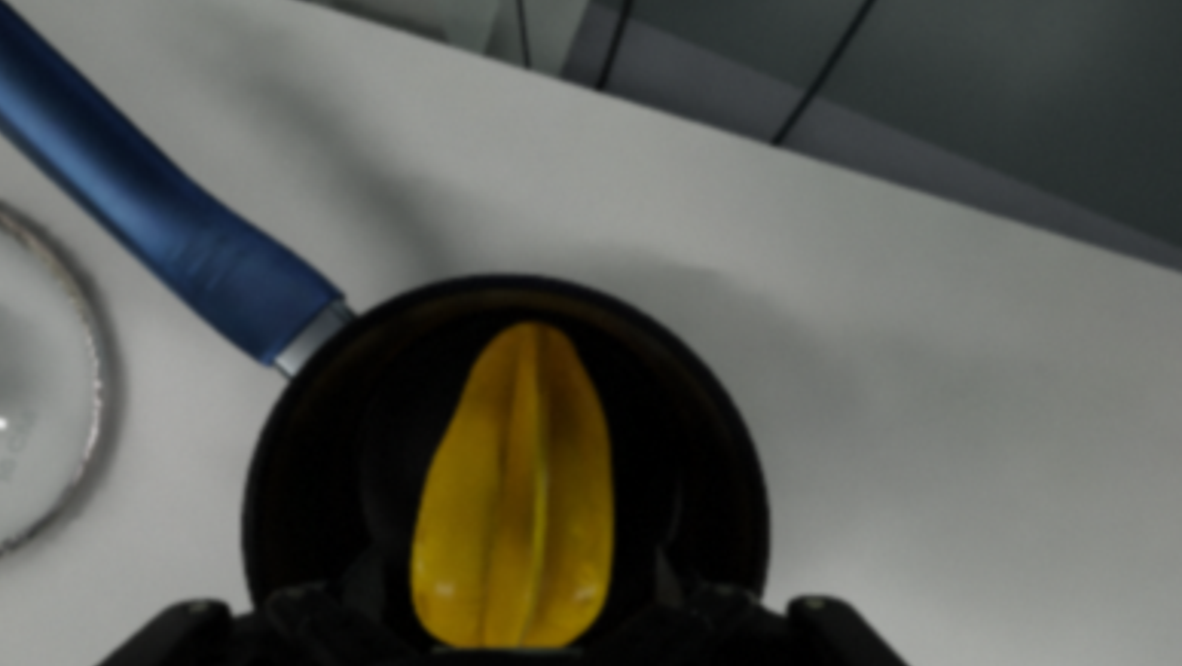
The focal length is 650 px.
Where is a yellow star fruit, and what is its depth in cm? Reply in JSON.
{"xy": [487, 557], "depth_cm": 24.2}
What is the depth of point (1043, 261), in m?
0.294
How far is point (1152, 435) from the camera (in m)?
0.298
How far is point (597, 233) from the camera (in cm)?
29.3
